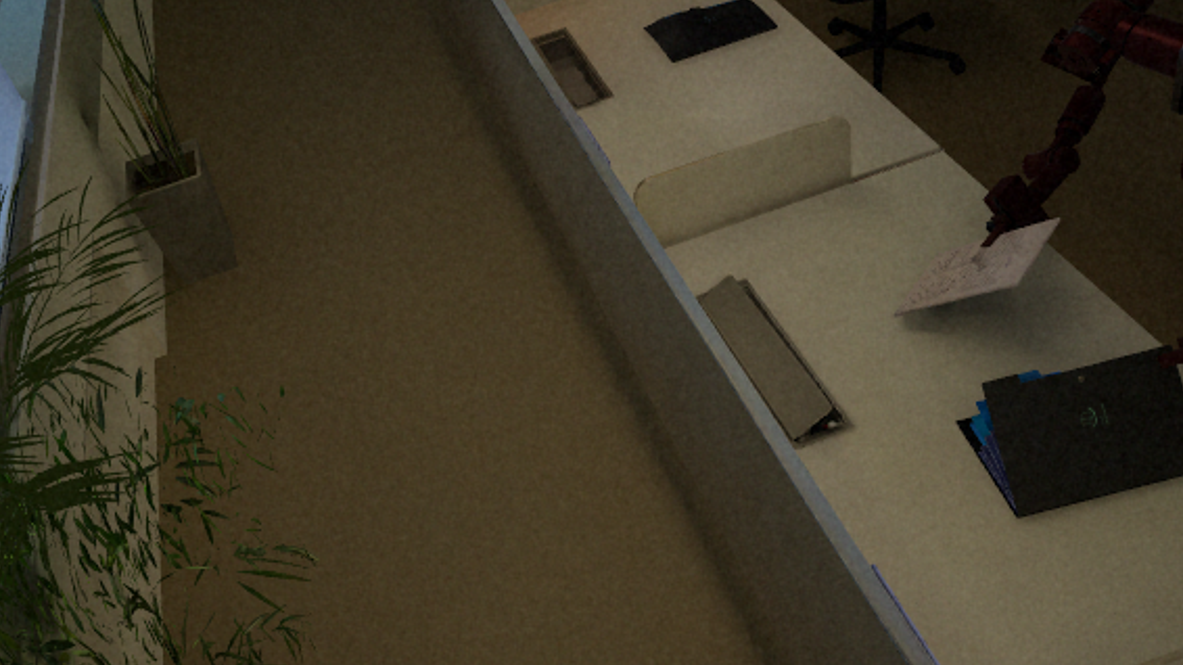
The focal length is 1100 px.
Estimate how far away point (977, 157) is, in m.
3.80
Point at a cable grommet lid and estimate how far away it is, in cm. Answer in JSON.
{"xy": [763, 352], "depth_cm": 230.5}
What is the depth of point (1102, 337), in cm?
217.8
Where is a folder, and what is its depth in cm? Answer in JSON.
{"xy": [680, 32], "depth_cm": 333.5}
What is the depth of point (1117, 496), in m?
1.92
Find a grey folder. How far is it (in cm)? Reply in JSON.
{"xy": [1033, 429], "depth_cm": 192.2}
